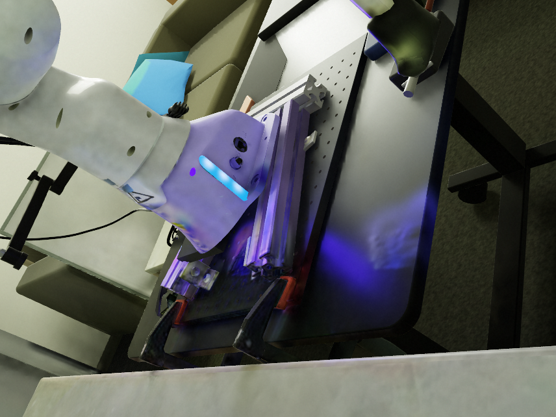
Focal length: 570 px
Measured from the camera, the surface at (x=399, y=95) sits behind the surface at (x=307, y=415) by 21.0 cm.
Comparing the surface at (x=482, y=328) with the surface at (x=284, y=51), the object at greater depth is the surface at (x=482, y=328).
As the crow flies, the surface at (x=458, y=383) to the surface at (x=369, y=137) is 38.6 cm.
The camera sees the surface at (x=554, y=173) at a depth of 140.1 cm.
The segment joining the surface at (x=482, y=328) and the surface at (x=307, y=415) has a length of 93.7 cm.
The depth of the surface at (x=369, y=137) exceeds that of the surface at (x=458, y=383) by 31.7 cm.
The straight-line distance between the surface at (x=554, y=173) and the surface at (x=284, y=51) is 76.1 cm.
